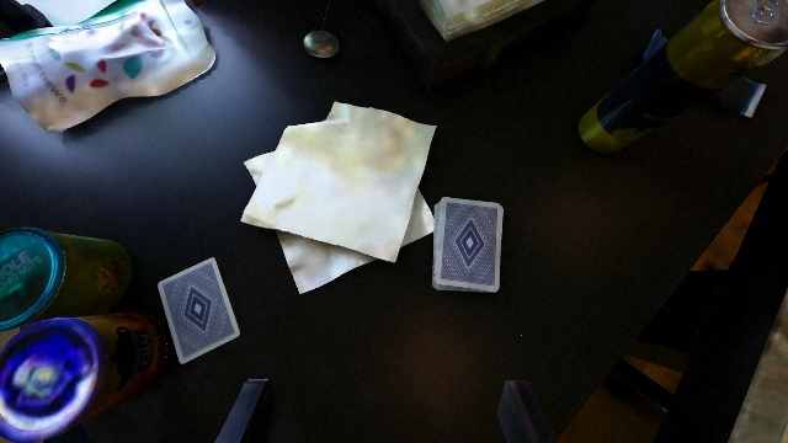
Are the jaws nearer the loose napkins at column 355, row 164 or pixel column 659, row 267?
=> the loose napkins at column 355, row 164
left/right + up/down from the tool axis to the black napkin holder at column 530, row 30
Report lengths in cm.
=> right 15.9 cm / up 17.0 cm
How far does the arm still need to advance before the fingertips are even with the blue lidded can at column 148, row 350 in cm?
=> 9.8 cm
Side offset from my fingertips to the playing card at column 192, row 313 in cm?
=> left 20.4 cm
